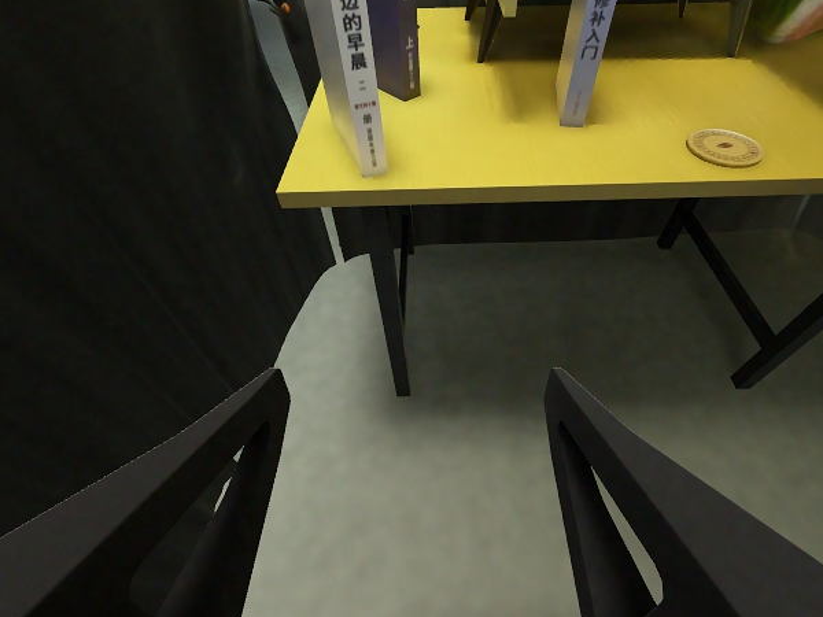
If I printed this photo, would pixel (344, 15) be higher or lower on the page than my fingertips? higher
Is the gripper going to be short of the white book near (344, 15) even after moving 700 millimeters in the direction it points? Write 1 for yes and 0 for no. 0
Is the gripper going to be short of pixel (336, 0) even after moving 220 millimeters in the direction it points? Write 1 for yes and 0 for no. 1
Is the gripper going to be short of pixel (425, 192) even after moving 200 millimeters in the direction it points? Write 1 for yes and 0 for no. 1
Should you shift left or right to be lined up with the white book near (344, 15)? left
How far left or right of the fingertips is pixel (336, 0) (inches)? left 3.6
